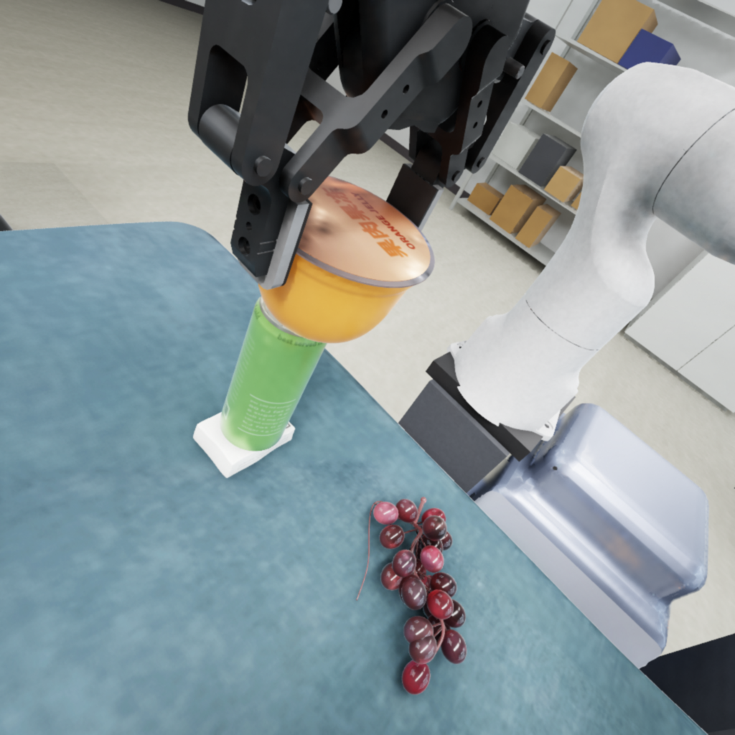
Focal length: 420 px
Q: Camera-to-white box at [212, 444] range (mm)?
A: 362
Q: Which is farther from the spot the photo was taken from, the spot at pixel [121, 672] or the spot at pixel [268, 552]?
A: spot at pixel [268, 552]
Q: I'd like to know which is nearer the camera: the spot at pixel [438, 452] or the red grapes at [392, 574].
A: red grapes at [392, 574]
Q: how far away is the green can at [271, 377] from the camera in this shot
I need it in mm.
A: 303
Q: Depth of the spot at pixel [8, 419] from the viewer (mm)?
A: 326
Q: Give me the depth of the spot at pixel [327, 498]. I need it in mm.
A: 392
